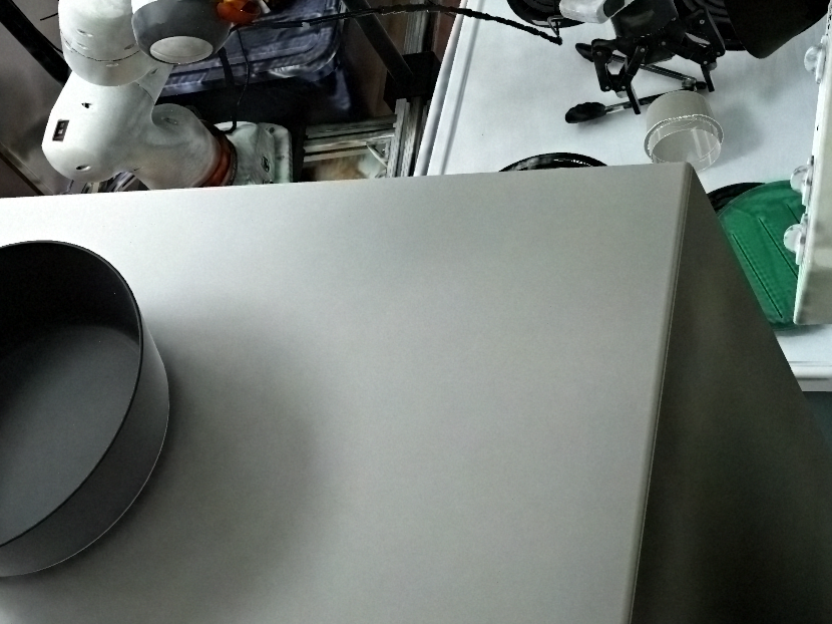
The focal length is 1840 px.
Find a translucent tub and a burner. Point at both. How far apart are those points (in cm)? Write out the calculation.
Translucent tub: pixel (669, 141), depth ≈ 222.6 cm
Burner: pixel (699, 1), depth ≈ 232.6 cm
Offset across the image ≈ 18.6 cm
Depth offset = 232.6 − 222.6 = 10.0 cm
Total distance = √(offset across the image² + depth offset²) = √(18.6² + 10.0²) = 21.1 cm
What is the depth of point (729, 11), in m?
1.27
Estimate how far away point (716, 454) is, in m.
1.29
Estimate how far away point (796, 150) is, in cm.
216.1
